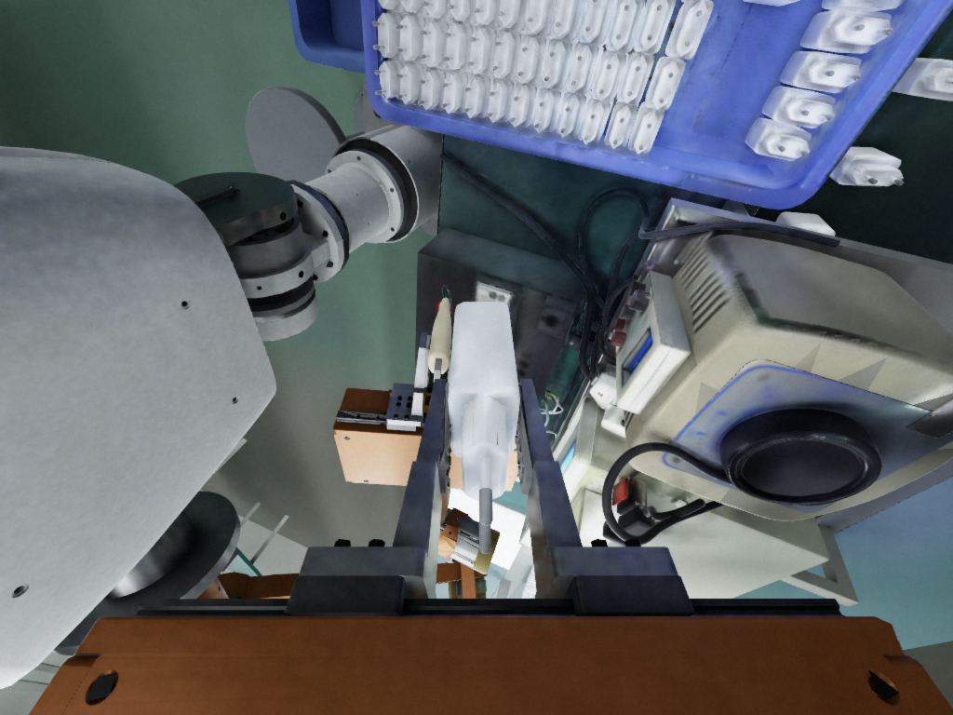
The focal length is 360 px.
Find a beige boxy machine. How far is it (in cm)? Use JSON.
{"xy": [720, 368], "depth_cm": 25.7}
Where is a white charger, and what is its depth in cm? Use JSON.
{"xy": [486, 422], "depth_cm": 10.9}
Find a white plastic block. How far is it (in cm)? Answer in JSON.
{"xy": [835, 30], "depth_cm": 28.6}
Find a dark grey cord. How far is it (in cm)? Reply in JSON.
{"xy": [717, 225], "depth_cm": 33.2}
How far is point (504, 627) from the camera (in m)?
0.07
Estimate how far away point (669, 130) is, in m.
0.41
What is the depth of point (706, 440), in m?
0.30
